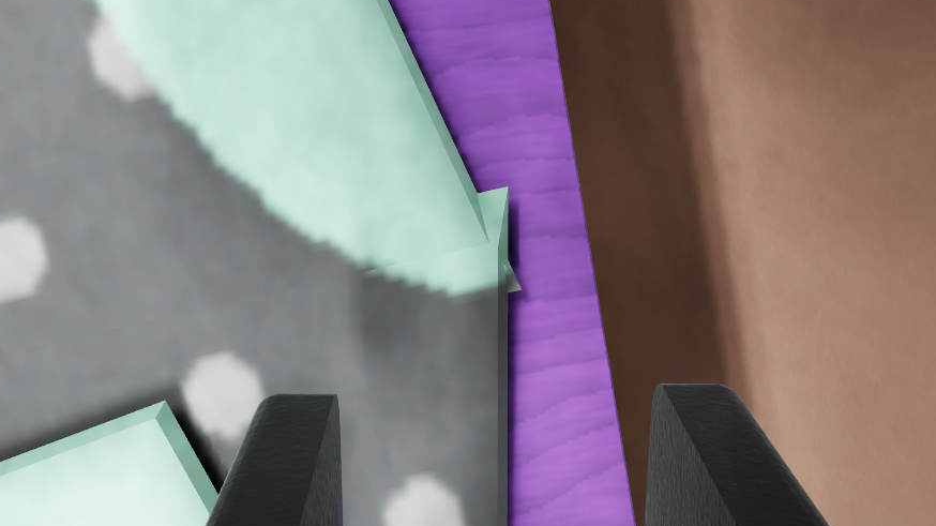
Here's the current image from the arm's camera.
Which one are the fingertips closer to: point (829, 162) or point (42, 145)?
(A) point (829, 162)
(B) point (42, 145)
B
